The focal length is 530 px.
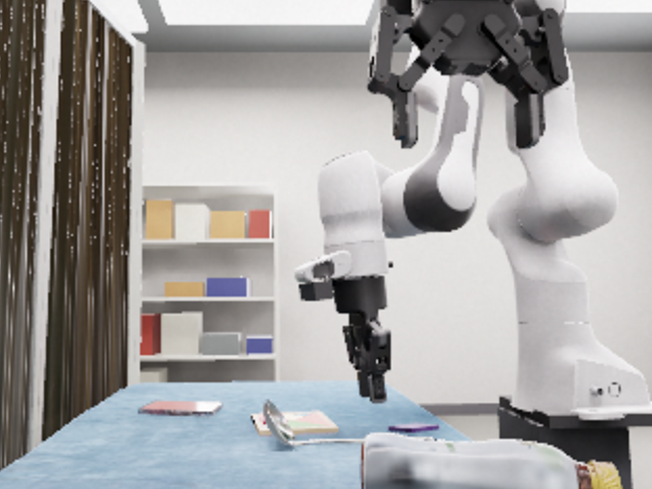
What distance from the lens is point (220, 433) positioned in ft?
2.50

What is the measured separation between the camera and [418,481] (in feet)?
1.57

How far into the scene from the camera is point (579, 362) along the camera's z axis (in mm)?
872

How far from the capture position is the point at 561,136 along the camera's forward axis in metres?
0.92

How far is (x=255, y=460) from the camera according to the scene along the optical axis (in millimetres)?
633

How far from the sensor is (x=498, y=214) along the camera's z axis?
1003 millimetres

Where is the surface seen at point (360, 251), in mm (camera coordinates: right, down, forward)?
(38, 11, 730)

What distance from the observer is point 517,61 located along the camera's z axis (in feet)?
1.36

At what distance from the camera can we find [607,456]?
0.86 m

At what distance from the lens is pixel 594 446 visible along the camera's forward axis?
0.86 metres
